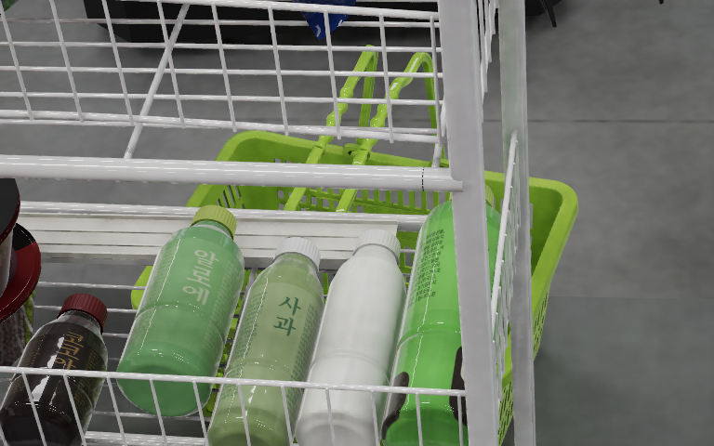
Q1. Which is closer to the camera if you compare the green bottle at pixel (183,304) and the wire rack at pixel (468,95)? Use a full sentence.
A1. In this photo, of the green bottle at pixel (183,304) and the wire rack at pixel (468,95), the one closer to the camera is the wire rack.

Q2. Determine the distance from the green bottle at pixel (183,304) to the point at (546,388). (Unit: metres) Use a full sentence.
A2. In the real scene, the green bottle at pixel (183,304) and the point at (546,388) are separated by 0.59 metres, point to point.

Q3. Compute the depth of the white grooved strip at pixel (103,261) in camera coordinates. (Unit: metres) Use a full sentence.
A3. The camera is separated from the white grooved strip at pixel (103,261) by 1.21 metres.

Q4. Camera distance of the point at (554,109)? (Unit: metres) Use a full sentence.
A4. In this image, the depth of the point at (554,109) is roughly 1.90 metres.

